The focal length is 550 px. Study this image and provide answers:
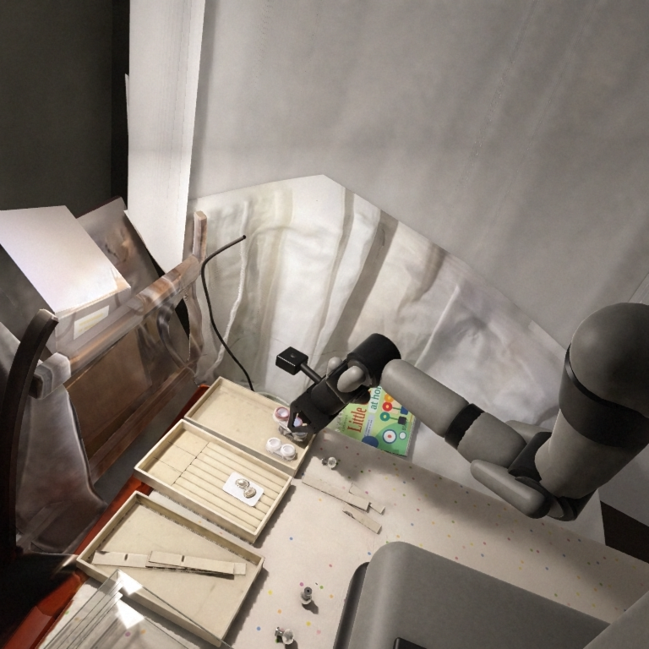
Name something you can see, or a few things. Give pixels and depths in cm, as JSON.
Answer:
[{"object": "long beige divider", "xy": [133, 562], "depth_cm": 77.3}, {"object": "beige ribbed tray", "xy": [193, 481], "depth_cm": 89.3}, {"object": "white earring card", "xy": [242, 493], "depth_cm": 89.1}, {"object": "black cord", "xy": [208, 298], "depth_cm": 90.1}]

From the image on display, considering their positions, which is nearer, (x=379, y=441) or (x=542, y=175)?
(x=542, y=175)

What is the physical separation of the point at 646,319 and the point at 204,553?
0.671 meters

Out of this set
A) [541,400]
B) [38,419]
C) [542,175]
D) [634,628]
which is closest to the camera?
[634,628]

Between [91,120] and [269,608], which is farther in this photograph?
[91,120]

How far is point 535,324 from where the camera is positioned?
1.127 meters

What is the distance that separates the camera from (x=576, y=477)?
0.548m

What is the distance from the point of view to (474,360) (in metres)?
1.138

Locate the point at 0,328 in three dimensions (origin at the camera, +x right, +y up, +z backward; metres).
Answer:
(-0.411, -0.005, -0.698)

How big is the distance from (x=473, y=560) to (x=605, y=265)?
0.583 metres

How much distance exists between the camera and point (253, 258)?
3.690ft

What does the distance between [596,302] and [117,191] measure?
1576mm

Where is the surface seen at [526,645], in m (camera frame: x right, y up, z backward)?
(0.224, -0.357, -0.612)

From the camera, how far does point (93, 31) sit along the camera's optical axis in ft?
5.142

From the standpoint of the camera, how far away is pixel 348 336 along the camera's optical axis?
3.907 feet

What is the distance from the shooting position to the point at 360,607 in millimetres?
639

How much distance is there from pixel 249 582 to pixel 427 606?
271 millimetres

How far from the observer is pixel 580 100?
35.15 inches
